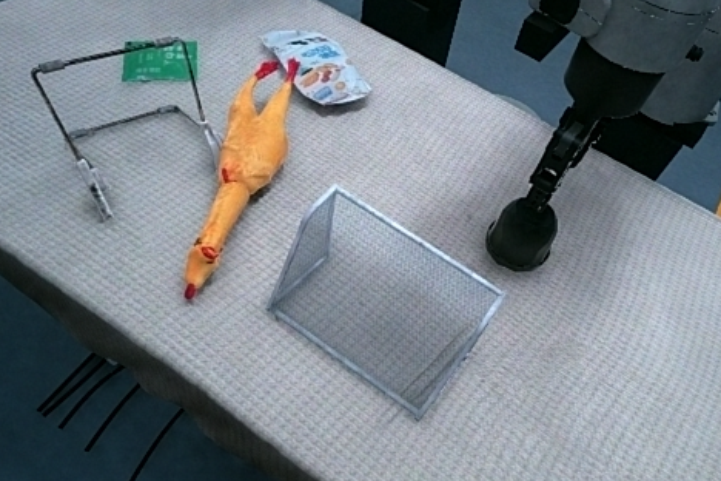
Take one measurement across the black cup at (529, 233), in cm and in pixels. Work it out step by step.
Physical size ≈ 7.1 cm
Edge pixels: (498, 215), (551, 246)
Size in the image = sqrt((551 - 498)^2 + (246 - 215)^2) = 61 px
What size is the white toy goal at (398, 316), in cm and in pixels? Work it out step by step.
Physical size ≈ 19.8 cm
Edge pixels: (291, 247), (465, 359)
Size in the image = sqrt((465 - 291)^2 + (359 - 247)^2) = 207 px
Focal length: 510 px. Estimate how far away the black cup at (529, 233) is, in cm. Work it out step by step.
Depth = focal length * physical size / size in the image = 510 * 7.1 / 61 = 59.4 cm
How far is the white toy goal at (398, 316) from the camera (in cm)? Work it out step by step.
Depth = focal length * physical size / size in the image = 510 * 19.8 / 207 = 48.8 cm
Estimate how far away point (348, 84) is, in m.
0.72
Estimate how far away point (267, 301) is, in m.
0.55
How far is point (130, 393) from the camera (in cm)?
117.7
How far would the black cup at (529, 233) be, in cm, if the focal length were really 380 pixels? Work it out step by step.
Depth = focal length * physical size / size in the image = 380 * 7.1 / 61 = 44.2 cm
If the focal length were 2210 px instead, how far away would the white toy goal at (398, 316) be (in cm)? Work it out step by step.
Depth = focal length * physical size / size in the image = 2210 * 19.8 / 207 = 211.4 cm
